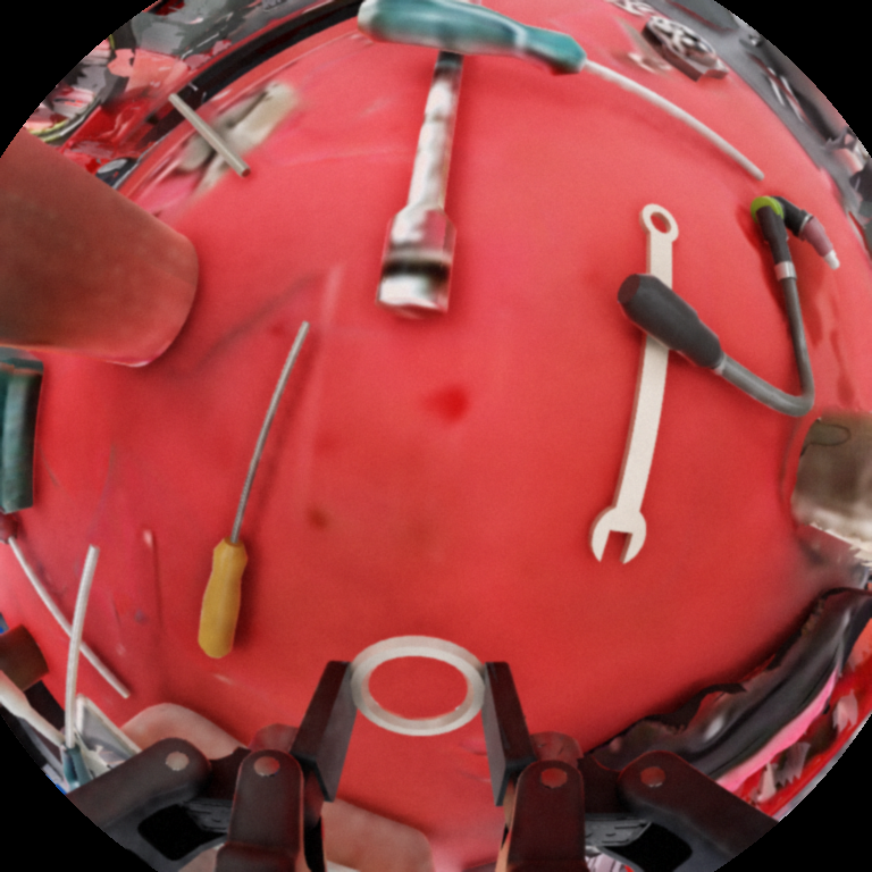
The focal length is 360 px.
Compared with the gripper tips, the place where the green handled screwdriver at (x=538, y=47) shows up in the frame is higher.
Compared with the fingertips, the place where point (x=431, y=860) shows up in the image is lower.
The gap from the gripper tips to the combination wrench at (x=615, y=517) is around 8.9cm.
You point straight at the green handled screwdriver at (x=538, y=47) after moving 4.9cm right and 23.7cm up.
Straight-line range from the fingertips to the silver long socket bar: 11.7cm.
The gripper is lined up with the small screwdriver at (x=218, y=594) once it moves 7.8cm left and 1.1cm up.
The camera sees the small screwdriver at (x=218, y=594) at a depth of 10.9cm.
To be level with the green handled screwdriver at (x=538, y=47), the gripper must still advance 0.6cm.
